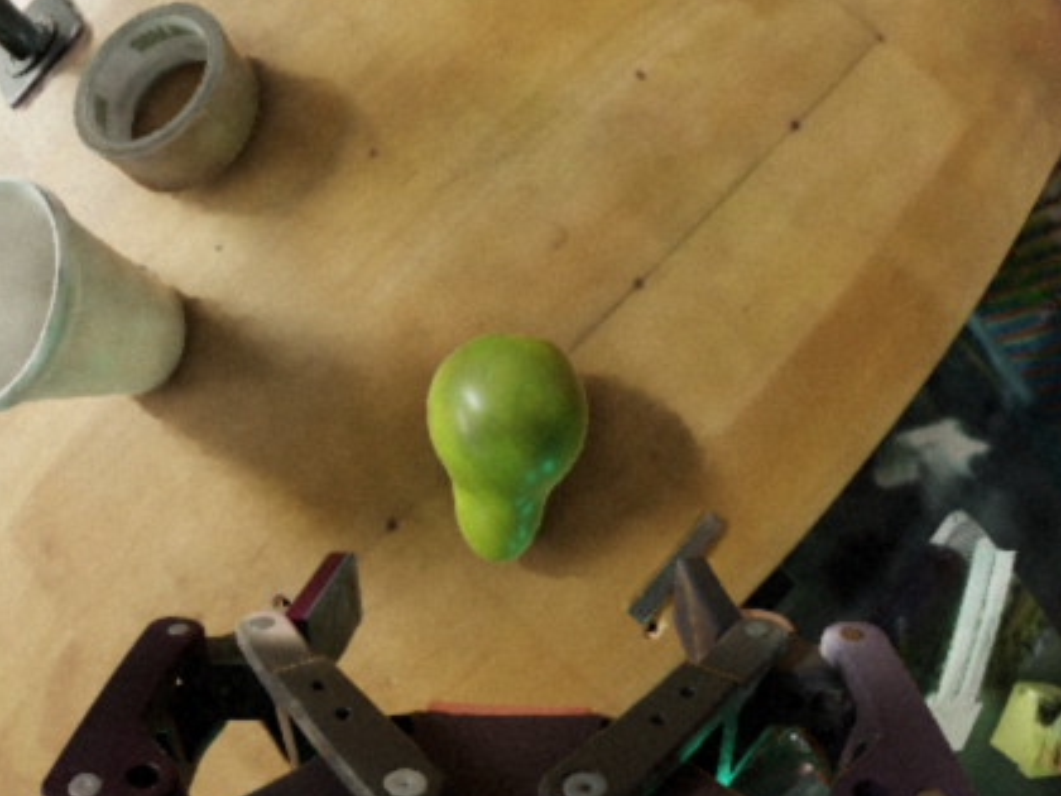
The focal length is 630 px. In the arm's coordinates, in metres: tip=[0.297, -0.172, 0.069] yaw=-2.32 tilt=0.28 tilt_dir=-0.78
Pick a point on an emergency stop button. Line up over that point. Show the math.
Emergency stop button: pixel (1037, 729)
Where the gripper would land: (520, 530)
Gap right in the picture ~ 0.370 m
Gap up in the picture ~ -0.195 m
Picture right, in the arm's axes = (cos(yaw), sin(yaw)) = (cos(-2.32), sin(-2.32)) = (-0.681, -0.732)
Picture up, in the arm's axes = (-sin(yaw), cos(yaw)) = (0.732, -0.681)
Move = gap right * picture right + gap up * picture up = 0.370 * (-0.681, -0.732) + (-0.195) * (0.732, -0.681) = (-0.395, -0.138) m
Goal = tip + move = (0.297, -0.172) + (-0.395, -0.138) = (-0.098, -0.310) m
Distance to move = sqrt((-0.395)**2 + (-0.138)**2) = 0.418 m
Already lined up (within 0.02 m)? 0.418 >= 0.02, so no
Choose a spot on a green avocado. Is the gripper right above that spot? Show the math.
Green avocado: pixel (531, 420)
Where the gripper would land: (520, 530)
Gap right in the picture ~ 0.004 m
Gap up in the picture ~ 0.044 m
Picture right, in the arm's axes = (cos(yaw), sin(yaw)) = (cos(-2.32), sin(-2.32)) = (-0.681, -0.732)
Picture up, in the arm's axes = (-sin(yaw), cos(yaw)) = (0.732, -0.681)
Move = gap right * picture right + gap up * picture up = 0.004 * (-0.681, -0.732) + 0.044 * (0.732, -0.681) = (0.029, -0.033) m
Goal = tip + move = (0.297, -0.172) + (0.029, -0.033) = (0.326, -0.205) m
Distance to move = sqrt(0.029**2 + (-0.033)**2) = 0.044 m
Lined up (within 0.02 m)? 0.044 >= 0.02, so no
